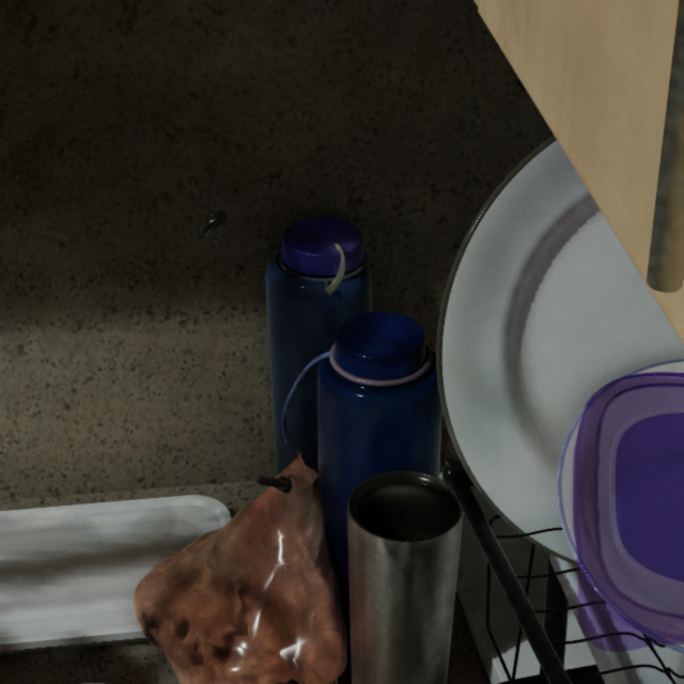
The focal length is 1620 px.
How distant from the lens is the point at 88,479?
4.735 feet

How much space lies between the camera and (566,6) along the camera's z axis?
0.69 m

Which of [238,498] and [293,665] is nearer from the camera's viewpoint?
[293,665]

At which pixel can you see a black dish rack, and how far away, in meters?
(547, 650), 0.798 meters

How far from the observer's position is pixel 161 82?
1.26 m

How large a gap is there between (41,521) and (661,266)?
0.97m

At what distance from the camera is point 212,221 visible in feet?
1.96

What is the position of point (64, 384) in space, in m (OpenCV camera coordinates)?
(-0.238, 0.036, 1.388)

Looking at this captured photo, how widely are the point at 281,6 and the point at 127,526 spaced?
459 millimetres

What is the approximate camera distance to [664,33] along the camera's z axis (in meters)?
0.57

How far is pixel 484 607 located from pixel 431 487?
166 mm

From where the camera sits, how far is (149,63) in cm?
124.6

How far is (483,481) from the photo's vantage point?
88.8cm

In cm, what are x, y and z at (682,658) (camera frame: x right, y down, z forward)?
(19.1, 17.7, 90.5)

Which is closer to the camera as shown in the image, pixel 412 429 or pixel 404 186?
pixel 412 429

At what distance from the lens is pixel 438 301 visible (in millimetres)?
1396

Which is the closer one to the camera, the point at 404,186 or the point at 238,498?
the point at 404,186

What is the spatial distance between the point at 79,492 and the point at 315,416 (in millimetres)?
258
